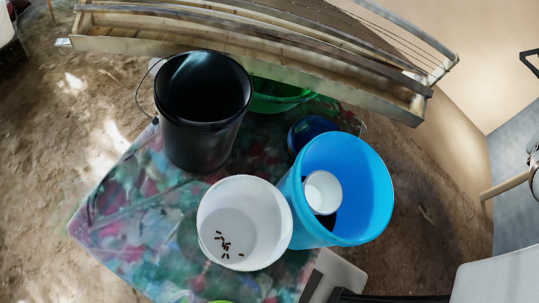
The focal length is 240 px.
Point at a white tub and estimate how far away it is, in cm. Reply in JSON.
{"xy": [224, 209], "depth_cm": 48.8}
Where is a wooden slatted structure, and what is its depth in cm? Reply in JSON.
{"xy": [275, 53], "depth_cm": 57.3}
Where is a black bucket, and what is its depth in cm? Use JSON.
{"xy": [190, 119], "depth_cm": 56.2}
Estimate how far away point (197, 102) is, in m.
0.539
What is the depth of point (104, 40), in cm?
44.5
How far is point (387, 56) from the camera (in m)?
0.558
